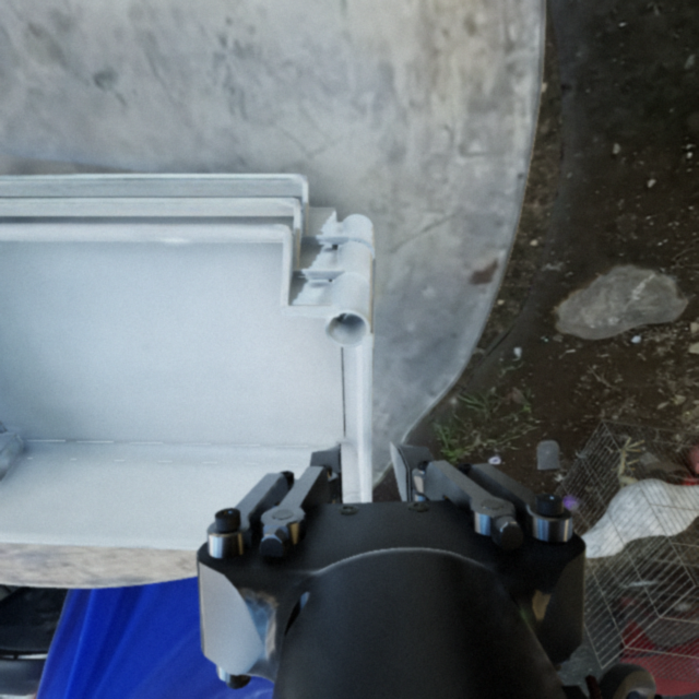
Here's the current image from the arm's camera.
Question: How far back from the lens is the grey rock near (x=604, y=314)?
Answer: Looks like 1029 millimeters.

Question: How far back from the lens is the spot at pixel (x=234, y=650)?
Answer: Looks like 108 millimeters.

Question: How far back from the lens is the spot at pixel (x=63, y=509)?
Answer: Looks like 317 millimeters.

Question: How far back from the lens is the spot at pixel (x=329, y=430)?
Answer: Looks like 329 millimeters.

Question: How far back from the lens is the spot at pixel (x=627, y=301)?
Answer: Looks like 1007 millimeters.

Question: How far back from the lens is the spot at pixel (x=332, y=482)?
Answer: Looks like 163 millimeters.

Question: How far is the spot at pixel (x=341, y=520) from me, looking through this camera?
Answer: I'd say 132 millimeters.

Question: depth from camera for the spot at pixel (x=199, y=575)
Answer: Close to 114 millimeters.

